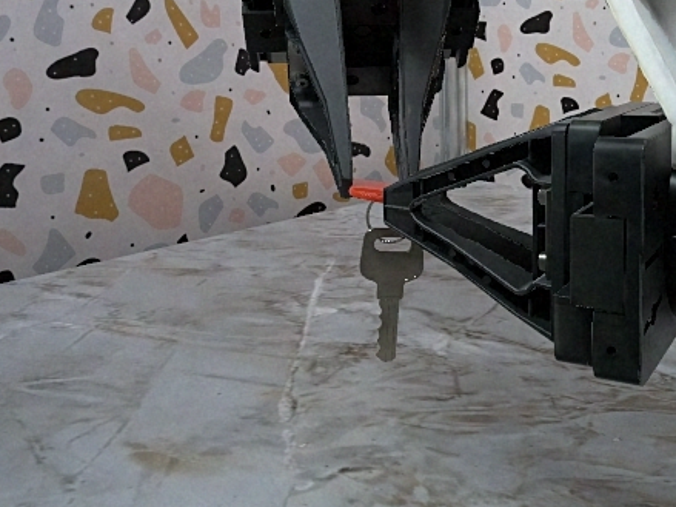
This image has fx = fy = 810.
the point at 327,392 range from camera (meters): 0.481
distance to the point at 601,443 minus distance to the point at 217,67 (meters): -0.484
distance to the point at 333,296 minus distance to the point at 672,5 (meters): 0.421
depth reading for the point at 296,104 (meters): 0.364
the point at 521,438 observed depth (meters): 0.413
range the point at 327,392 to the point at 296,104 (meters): 0.186
